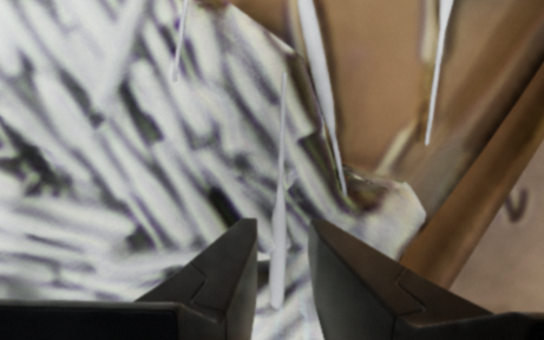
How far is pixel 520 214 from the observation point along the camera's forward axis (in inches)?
6.75

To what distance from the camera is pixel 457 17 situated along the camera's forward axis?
0.472ft

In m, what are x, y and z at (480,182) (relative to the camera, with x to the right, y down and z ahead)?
(0.068, 0.004, 0.139)

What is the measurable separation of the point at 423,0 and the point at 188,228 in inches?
4.45

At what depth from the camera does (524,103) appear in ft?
0.474

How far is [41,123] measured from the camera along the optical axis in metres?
0.127

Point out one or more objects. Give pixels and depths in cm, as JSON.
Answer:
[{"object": "thin white stick", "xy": [280, 250], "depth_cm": 14.7}]

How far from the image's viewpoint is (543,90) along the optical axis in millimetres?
134

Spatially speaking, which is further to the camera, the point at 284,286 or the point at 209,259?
the point at 284,286

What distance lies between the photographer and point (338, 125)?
155 mm

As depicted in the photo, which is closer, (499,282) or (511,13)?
(511,13)

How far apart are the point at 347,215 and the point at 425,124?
0.146 feet

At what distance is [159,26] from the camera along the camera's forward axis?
5.23 inches

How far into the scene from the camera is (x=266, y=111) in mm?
139

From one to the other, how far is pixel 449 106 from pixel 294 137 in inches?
2.30

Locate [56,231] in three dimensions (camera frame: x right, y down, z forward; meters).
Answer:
(-0.075, 0.022, 0.132)

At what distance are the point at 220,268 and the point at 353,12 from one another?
10.9cm

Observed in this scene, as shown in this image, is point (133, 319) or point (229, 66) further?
point (229, 66)
